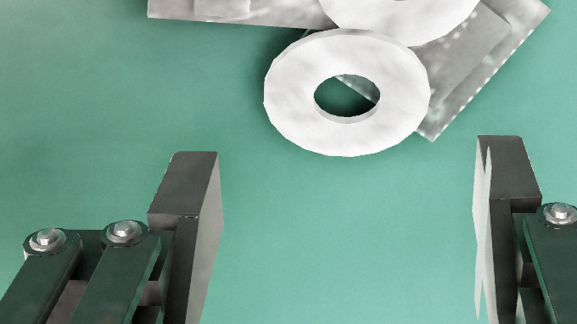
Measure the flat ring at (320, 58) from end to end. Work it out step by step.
Actual size: about 3.3 cm
Endpoints: (264, 88), (430, 96)
Apparent size = sqrt((430 - 264)^2 + (96 - 88)^2) = 166 px
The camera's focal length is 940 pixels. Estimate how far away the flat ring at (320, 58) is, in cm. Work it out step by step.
Distance = focal length * actual size / apparent size = 940 * 3.3 / 166 = 18.7 cm
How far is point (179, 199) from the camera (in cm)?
14.6
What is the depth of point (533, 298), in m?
0.12
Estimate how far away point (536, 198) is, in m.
0.14
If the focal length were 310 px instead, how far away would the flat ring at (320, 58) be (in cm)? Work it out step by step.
Distance = focal length * actual size / apparent size = 310 * 3.3 / 166 = 6.2 cm
